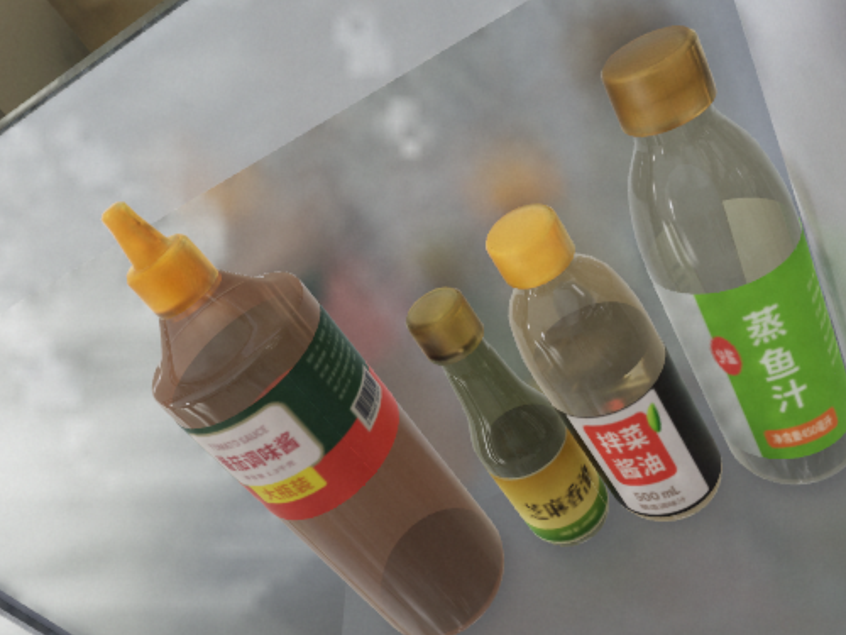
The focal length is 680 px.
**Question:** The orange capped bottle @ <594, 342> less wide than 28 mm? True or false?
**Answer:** false

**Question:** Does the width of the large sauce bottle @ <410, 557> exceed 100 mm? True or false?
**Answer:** false

